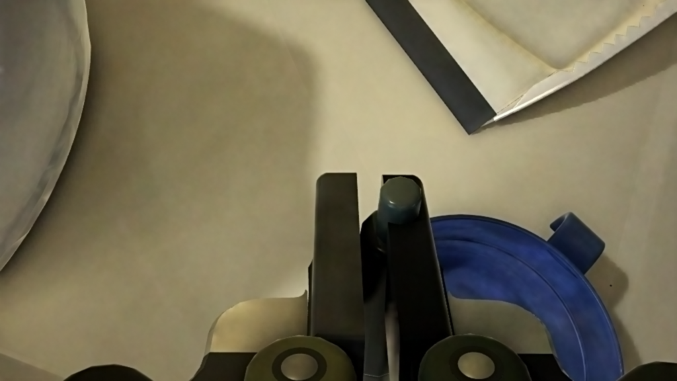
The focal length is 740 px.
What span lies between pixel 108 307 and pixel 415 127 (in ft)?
0.50

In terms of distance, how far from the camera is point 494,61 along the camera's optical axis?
333mm

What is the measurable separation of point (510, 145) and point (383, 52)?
0.235 ft

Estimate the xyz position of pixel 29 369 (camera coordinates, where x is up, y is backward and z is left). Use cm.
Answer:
(-7.1, -29.5, 12.2)

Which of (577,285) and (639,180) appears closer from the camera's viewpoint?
(577,285)

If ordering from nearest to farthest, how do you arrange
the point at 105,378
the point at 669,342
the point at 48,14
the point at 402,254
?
1. the point at 105,378
2. the point at 402,254
3. the point at 48,14
4. the point at 669,342

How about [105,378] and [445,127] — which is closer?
[105,378]

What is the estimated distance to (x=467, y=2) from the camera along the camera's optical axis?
34.8 cm

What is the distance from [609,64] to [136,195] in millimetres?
222

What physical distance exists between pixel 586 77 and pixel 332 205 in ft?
0.88

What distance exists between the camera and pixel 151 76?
332 mm

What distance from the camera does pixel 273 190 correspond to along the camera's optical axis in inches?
12.62

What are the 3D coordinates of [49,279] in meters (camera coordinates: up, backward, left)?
(-0.036, -0.305, 0.118)

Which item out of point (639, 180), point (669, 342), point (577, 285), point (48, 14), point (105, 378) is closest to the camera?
point (105, 378)

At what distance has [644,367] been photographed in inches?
3.11

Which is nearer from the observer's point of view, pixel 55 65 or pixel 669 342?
pixel 55 65

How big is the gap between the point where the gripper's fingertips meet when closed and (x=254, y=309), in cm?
3.4

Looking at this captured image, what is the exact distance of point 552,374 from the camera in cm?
8.5

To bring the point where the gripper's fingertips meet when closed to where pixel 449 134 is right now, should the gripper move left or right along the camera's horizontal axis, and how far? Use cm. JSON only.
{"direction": "right", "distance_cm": 4.4}

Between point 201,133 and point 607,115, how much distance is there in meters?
0.18

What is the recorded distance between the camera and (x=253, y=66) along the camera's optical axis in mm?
336

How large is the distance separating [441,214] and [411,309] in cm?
23.4

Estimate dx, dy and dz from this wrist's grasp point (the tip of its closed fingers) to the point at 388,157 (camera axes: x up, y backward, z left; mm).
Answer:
(21, -204, -17)

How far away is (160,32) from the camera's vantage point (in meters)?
0.34

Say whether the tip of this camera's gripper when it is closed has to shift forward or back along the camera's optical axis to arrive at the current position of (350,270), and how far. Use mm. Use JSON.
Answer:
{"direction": "back", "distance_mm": 27}

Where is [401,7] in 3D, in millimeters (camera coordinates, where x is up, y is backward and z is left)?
(84, -342, -29)

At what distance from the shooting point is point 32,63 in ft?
0.80
